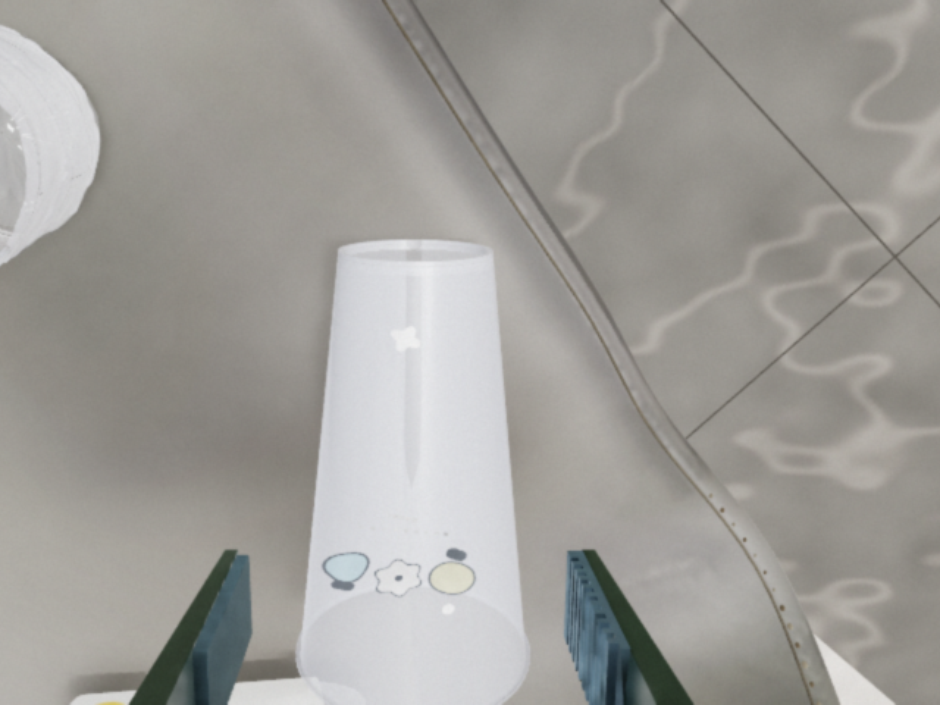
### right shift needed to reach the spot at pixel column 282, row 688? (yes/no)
No

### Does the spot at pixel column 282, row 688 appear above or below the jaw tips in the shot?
Below

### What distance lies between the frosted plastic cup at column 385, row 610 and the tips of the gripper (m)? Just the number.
0.046

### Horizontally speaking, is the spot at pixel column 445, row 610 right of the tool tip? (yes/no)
Yes

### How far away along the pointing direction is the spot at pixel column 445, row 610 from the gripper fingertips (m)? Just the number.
0.037

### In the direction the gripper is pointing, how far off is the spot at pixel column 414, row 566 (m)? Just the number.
0.037

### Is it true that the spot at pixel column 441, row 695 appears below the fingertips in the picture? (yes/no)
Yes

